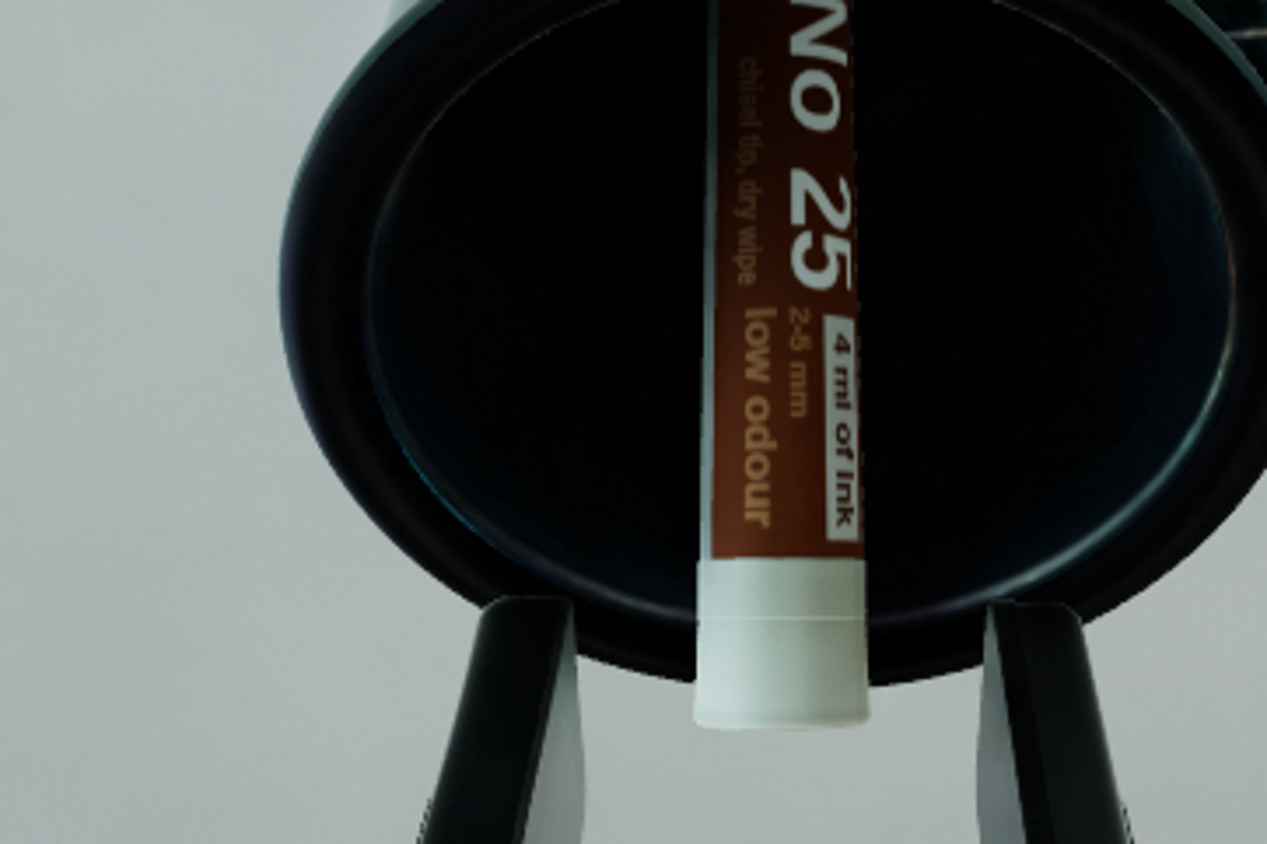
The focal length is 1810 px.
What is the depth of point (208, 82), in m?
0.274
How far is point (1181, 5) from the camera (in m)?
0.161
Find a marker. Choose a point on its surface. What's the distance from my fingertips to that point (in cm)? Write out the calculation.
Where the fingertips would meet: pixel (779, 687), depth ~ 14.8 cm
Marker: pixel (782, 390), depth ~ 20.0 cm
Forward = object depth - fingertip depth = 20.0 - 14.8 = 5.2 cm
Right of the fingertips ~ 0.0 cm
Down from the fingertips ~ -1.9 cm
Distance = sqrt(forward**2 + right**2 + down**2) = sqrt(5.2**2 + 0.0**2 + (-1.9)**2) = 5.5 cm
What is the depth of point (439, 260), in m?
0.214
